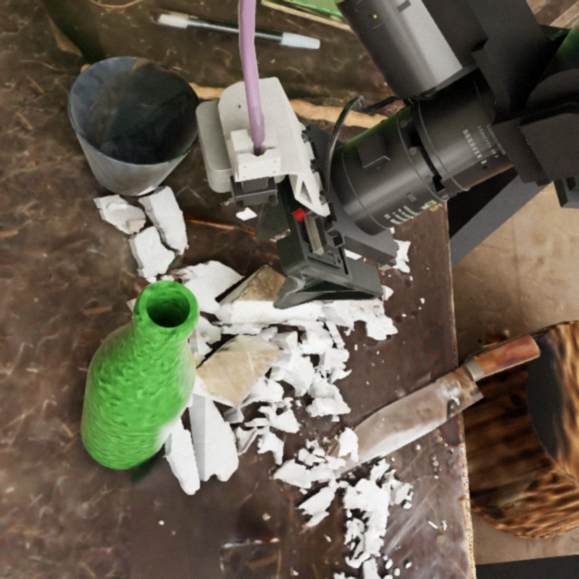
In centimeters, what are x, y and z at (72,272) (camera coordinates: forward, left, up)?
(52.0, 16.0, 1.2)

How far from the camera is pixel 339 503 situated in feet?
1.671

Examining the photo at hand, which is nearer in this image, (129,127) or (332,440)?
(332,440)

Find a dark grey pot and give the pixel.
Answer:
[128, 140]

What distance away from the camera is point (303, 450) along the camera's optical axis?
20.25 inches

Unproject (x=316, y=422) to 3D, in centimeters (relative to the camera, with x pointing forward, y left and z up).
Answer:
(52.9, -2.0, -10.0)

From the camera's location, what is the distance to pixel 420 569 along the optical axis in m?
0.507

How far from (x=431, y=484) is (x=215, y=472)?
16.8 centimetres

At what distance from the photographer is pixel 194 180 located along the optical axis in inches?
22.93

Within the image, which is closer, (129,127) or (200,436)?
(200,436)

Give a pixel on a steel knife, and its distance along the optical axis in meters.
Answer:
(429, 411), 0.558 meters

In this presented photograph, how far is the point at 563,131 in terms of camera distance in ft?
0.998

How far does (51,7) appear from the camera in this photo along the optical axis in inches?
24.03

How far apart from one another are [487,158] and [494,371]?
0.266m

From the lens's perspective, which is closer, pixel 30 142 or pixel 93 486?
pixel 93 486

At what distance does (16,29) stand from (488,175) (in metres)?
0.426

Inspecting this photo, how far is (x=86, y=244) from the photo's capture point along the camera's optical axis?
532 mm

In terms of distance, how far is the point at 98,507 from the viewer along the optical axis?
1.514 ft

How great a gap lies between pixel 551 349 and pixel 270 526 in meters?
0.581

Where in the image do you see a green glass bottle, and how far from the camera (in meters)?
[151, 390], 0.335 meters
